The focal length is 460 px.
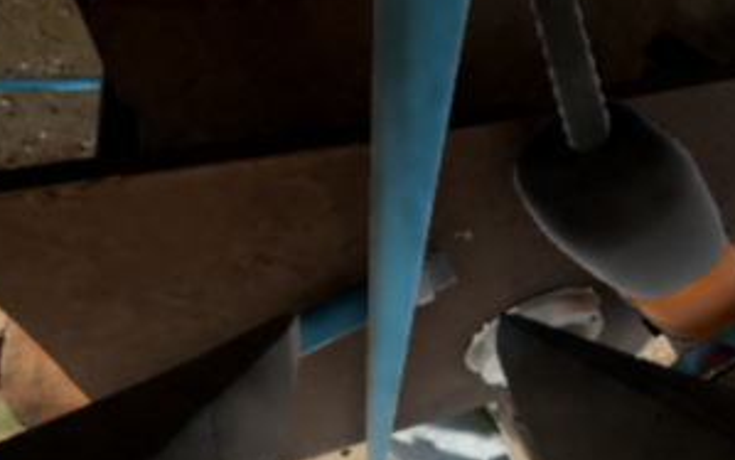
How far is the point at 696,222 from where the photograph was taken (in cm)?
18.6

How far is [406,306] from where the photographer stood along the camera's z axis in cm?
19.3

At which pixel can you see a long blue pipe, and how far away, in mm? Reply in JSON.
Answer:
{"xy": [404, 138], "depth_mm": 120}

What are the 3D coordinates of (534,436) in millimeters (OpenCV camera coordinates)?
(34, 42, 94)

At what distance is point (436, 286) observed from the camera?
231 millimetres

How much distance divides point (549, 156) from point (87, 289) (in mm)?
203

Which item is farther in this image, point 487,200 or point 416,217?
point 487,200

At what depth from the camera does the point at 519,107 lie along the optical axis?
0.701 ft

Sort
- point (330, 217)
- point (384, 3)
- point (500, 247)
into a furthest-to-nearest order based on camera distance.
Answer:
1. point (500, 247)
2. point (330, 217)
3. point (384, 3)

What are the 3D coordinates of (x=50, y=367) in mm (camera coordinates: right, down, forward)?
(-660, 288, 947)

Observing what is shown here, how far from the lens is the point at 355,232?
8.89 inches

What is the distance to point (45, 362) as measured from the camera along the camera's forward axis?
951mm

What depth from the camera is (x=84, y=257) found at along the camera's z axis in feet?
0.611

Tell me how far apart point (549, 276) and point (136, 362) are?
0.852ft

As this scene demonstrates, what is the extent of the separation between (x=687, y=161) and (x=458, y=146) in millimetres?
84

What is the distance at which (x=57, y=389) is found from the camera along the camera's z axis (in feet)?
3.024

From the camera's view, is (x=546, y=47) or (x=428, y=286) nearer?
(x=546, y=47)

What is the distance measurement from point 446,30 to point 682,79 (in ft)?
0.634
